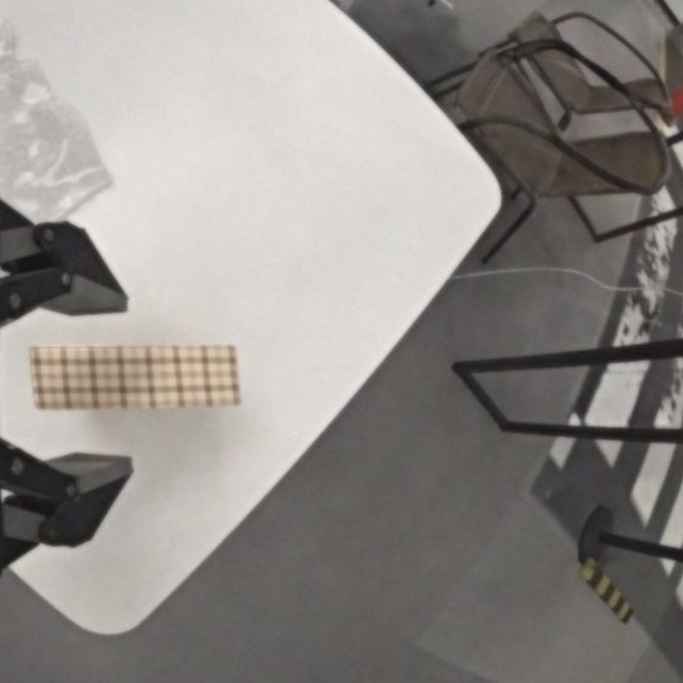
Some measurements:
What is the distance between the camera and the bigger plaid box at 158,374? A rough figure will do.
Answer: 19 cm
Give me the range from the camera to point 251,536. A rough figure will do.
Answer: 106 cm
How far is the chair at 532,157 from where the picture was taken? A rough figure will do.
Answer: 111 cm
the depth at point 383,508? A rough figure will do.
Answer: 123 cm
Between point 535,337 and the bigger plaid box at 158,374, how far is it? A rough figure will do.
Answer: 163 cm
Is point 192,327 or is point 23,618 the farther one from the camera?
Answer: point 23,618
